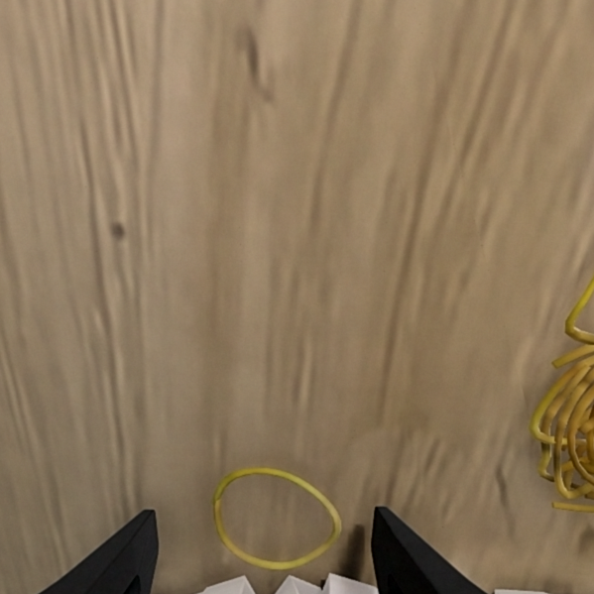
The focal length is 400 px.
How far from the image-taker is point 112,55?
8.0cm

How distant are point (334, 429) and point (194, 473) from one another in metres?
0.04

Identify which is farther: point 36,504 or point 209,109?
point 36,504

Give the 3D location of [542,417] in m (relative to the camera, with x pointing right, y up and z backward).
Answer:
(0.062, -0.031, -0.106)

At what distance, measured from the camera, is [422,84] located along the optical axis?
0.280 ft

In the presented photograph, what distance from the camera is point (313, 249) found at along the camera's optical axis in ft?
0.30

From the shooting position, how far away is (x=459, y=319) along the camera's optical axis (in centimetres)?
9.8

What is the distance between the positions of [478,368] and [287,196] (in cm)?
6.2

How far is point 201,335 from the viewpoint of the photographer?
0.312 ft

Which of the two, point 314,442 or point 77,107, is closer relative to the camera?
point 77,107

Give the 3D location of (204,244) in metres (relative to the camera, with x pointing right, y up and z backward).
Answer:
(-0.021, 0.012, -0.090)

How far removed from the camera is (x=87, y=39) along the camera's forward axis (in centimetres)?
7.9

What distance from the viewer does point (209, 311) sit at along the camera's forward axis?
0.09m

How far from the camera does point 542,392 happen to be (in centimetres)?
10.5

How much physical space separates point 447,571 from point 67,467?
9.4 cm

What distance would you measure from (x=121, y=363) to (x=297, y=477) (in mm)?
54
